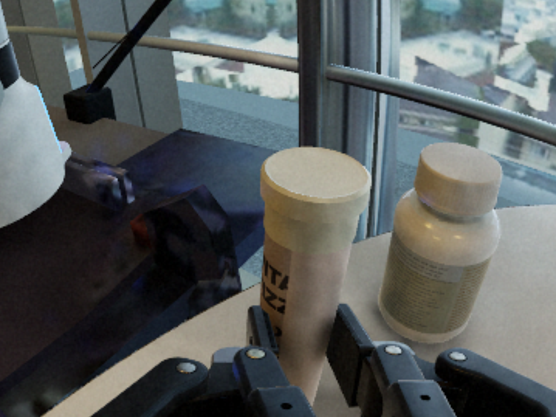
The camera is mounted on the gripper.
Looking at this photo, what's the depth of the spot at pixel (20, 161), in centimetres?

Roughly 34.5 cm from the viewpoint.

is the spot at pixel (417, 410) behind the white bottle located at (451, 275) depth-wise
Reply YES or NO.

NO

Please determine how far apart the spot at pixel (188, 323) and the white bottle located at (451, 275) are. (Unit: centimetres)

Somewhere around 13.9 cm.

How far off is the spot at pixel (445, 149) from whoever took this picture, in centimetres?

Approximately 21.2 cm.

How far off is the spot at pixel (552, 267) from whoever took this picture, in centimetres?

28.6 cm, roughly.

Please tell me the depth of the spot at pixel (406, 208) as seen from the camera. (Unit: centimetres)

Around 21.6 cm.

